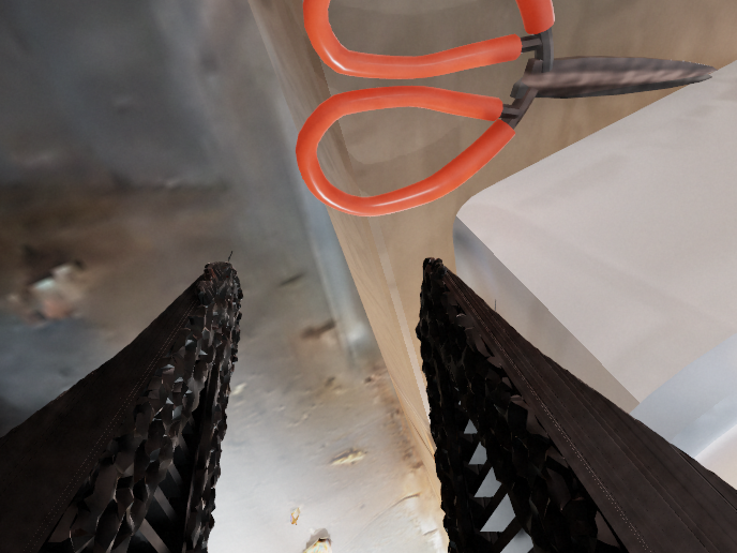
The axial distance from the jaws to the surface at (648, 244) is 0.047 meters.
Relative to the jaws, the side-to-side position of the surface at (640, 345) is 0.091 meters to the right.
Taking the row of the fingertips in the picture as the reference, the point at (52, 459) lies below it.
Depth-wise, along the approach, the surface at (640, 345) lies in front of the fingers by 0.007 meters.
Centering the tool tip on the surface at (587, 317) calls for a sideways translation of 0.085 meters to the right.
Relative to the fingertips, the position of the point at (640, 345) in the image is lower.
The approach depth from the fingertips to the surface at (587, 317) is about 0.022 meters.
